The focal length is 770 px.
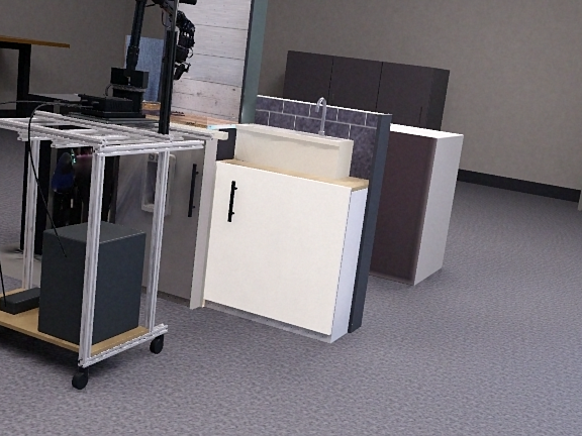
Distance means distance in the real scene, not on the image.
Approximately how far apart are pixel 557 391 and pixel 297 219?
0.895 m

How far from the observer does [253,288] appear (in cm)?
242.4

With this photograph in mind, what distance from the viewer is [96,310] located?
1861 millimetres

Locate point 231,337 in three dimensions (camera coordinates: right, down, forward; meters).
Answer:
(-0.176, 0.356, 2.288)

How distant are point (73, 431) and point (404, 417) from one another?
0.790 meters

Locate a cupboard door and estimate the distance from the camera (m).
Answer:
(266, 259), 2.389 m

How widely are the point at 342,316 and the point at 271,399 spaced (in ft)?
1.756

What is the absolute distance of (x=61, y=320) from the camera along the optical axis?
1.880 m

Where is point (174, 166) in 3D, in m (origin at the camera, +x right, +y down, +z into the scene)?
(-0.371, -0.166, 2.447)

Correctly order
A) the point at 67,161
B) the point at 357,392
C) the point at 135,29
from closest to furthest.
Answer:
the point at 357,392, the point at 135,29, the point at 67,161

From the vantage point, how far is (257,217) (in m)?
2.385

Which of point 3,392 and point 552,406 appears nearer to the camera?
point 3,392

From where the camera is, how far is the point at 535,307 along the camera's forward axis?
3000 millimetres

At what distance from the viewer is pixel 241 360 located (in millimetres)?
2125

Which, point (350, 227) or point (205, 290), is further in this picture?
point (205, 290)

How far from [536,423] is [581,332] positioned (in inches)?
35.66

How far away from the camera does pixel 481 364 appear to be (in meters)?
2.317

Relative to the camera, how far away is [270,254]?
2380 mm
